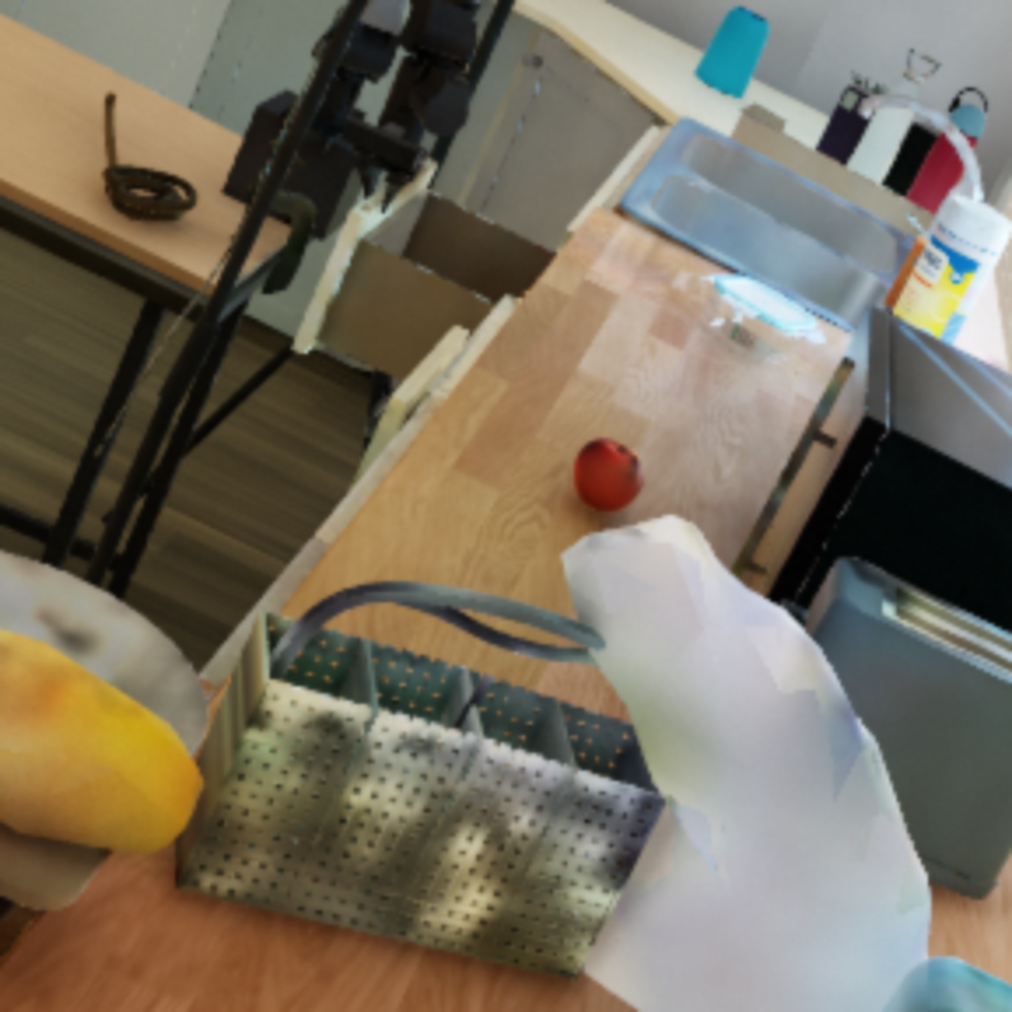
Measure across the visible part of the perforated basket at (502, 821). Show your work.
Actual size ≈ 26.2 cm
Edge pixels: (214, 714), (657, 816)
Size in pixels = sqrt((657 - 214)^2 + (816 - 714)^2) = 455 px
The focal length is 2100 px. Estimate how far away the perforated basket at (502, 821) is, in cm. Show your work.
Depth = focal length * actual size / size in pixels = 2100 * 26.2 / 455 = 120.9 cm
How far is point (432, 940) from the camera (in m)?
1.25
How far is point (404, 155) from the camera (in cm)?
247.5
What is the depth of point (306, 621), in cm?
116.5
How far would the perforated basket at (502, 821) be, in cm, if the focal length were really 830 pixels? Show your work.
Depth = focal length * actual size / size in pixels = 830 * 26.2 / 455 = 47.8 cm
